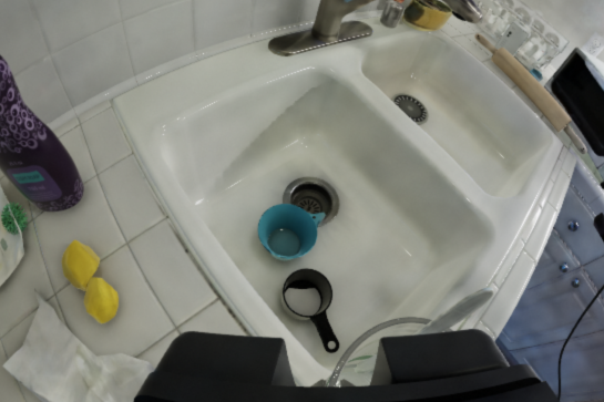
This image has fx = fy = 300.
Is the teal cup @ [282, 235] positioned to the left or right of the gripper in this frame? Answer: Left.
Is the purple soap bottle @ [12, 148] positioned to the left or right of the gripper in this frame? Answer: Left.
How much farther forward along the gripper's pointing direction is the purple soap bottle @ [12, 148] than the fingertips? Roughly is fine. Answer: 3 in.
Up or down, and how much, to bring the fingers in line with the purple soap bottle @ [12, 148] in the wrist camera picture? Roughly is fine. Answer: Up by 5 in.
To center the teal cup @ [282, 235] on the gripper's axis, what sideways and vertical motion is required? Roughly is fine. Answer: Left by 3 in; down by 3 in.
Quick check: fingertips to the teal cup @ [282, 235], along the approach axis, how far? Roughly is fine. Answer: 16 in.
